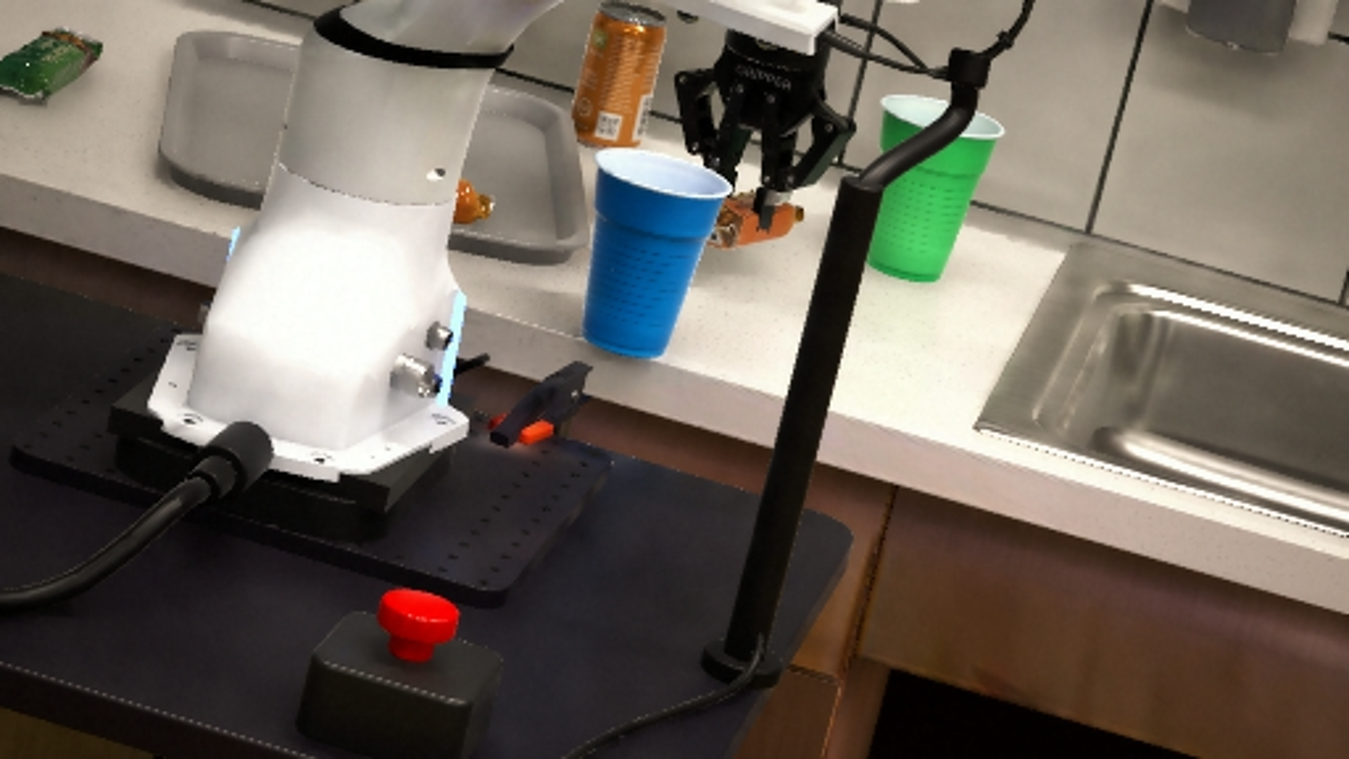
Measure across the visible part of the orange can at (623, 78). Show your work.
Real span ~ 5.7 cm
Edge pixels: (579, 68), (653, 85)
Apparent span = sqrt((653 - 579)**2 + (85 - 68)**2) = 76 px
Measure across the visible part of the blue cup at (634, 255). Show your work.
Real span ~ 14.1 cm
Edge pixels: (603, 350), (668, 155)
Apparent span = sqrt((668 - 603)**2 + (350 - 155)**2) = 206 px
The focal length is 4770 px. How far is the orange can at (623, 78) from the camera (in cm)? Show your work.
Distance = focal length * real span / apparent span = 4770 * 5.7 / 76 = 357.8 cm
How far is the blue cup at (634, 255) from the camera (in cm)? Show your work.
Distance = focal length * real span / apparent span = 4770 * 14.1 / 206 = 326.5 cm
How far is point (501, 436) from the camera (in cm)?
296.6
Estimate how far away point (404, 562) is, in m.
2.73
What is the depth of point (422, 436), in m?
2.82
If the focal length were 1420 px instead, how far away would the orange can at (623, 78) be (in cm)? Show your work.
Distance = focal length * real span / apparent span = 1420 * 5.7 / 76 = 106.5 cm
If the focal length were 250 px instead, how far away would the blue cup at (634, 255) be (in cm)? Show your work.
Distance = focal length * real span / apparent span = 250 * 14.1 / 206 = 17.1 cm
